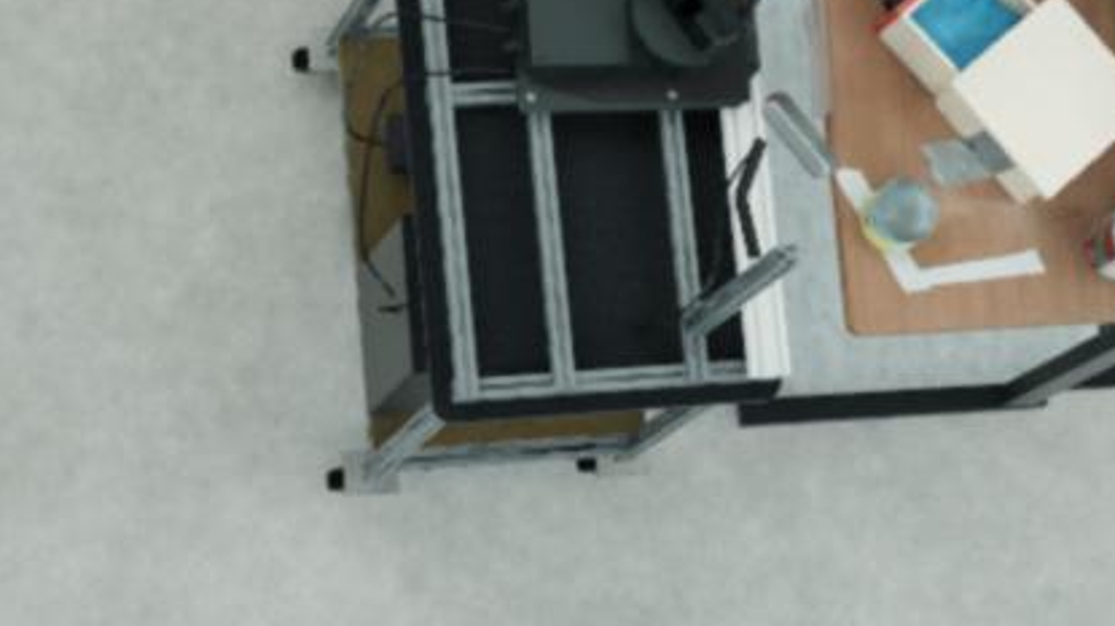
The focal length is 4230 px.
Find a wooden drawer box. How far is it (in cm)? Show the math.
Location: (1030, 71)
Edges: (994, 45), (1093, 160)
Size in the image = √((1093 - 994)² + (160 - 45)²) = 152 px
Actual size ≈ 14.7 cm
Depth = focal length · actual size / size in the image = 4230 · 14.7 / 152 = 409.1 cm
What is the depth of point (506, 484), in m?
4.664
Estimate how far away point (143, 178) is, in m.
4.653
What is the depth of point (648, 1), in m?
4.046
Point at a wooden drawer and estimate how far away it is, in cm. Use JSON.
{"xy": [901, 33], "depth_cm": 414.1}
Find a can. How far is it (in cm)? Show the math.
Location: (896, 208)
Edges: (868, 239), (929, 190)
Size in the image = √((929 - 868)² + (239 - 190)²) = 78 px
Actual size ≈ 7.7 cm
Depth = focal length · actual size / size in the image = 4230 · 7.7 / 78 = 417.6 cm
